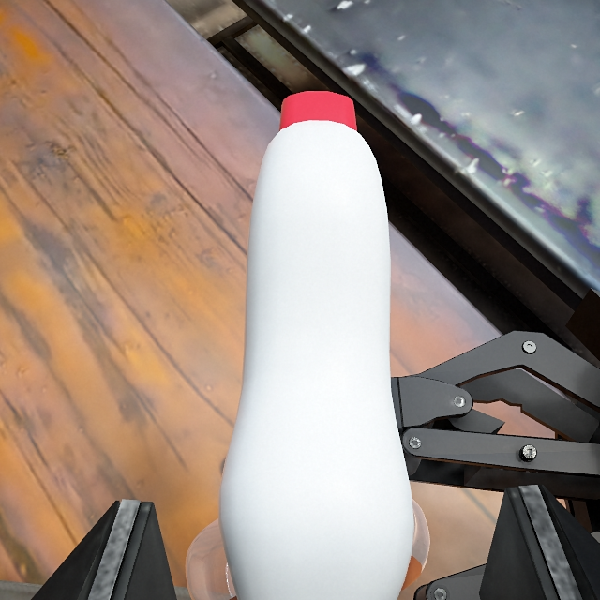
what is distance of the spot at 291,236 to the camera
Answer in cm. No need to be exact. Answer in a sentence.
The spot at 291,236 has a depth from the camera of 10 centimeters.
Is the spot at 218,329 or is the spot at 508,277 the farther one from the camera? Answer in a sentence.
Given the spot at 218,329 and the spot at 508,277, the farther one from the lens is the spot at 508,277.
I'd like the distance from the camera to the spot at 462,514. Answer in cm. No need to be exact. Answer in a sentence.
The spot at 462,514 lies at roughly 32 centimeters from the camera.
